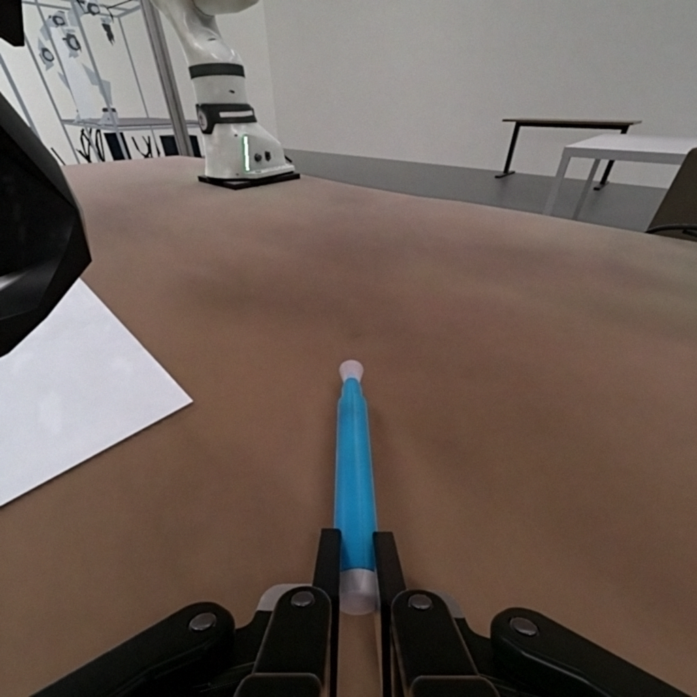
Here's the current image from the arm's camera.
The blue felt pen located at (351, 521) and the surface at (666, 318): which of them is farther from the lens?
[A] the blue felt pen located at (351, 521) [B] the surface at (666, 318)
[B]
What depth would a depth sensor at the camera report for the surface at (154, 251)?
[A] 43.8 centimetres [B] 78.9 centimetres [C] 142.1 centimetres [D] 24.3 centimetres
[A]
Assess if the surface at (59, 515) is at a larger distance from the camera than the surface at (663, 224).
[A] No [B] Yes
[A]
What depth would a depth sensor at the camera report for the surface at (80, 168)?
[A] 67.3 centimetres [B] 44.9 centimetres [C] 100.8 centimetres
[C]
